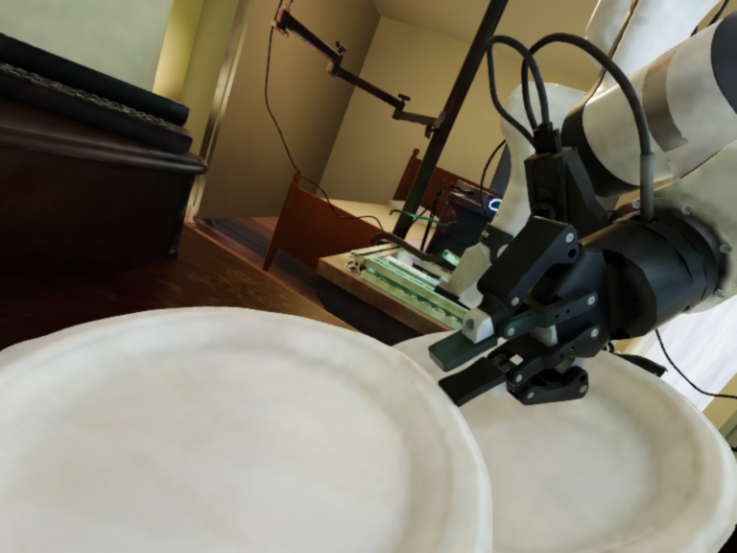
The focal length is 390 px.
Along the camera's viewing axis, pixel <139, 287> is 363 mm out.
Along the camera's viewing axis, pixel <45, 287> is 310 mm out.
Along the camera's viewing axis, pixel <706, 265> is 237 mm out.
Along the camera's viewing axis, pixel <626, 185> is 354 mm out.
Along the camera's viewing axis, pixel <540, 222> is 231 mm out.
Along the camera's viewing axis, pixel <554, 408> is 302 mm out.
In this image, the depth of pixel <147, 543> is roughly 144 mm.
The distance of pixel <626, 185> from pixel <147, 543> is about 420 mm.
